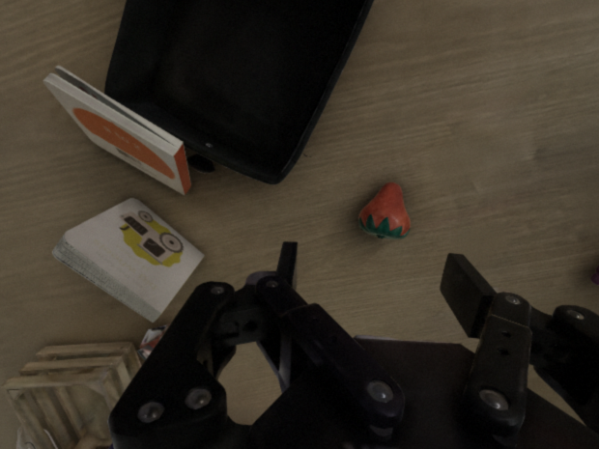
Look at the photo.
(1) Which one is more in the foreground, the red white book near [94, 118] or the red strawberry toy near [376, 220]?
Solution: The red white book, I think.
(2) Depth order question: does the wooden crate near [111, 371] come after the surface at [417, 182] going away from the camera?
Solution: Yep
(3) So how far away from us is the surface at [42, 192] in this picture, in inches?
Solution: About 13.0 inches.
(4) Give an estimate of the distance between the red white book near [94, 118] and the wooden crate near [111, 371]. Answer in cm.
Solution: 26.8 centimeters
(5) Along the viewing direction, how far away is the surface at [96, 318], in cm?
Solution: About 38.2 centimeters from the camera.
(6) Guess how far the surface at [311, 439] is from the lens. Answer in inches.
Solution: It's about 2.7 inches away.
